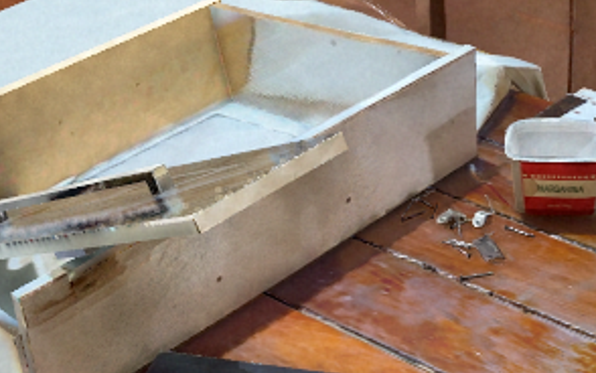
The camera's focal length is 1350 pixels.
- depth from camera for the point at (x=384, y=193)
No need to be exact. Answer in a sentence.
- It's 1.5 meters away.
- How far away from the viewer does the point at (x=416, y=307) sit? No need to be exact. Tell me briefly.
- Looks like 1.4 meters.
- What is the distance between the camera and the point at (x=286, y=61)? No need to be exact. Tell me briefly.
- Close to 1.7 meters.
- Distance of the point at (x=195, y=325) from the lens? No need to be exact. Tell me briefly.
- Depth: 1.4 meters.
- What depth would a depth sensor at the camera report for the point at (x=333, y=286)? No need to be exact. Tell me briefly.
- 1.4 meters, roughly.
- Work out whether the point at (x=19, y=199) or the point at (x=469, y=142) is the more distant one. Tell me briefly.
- The point at (x=469, y=142), I'd say.
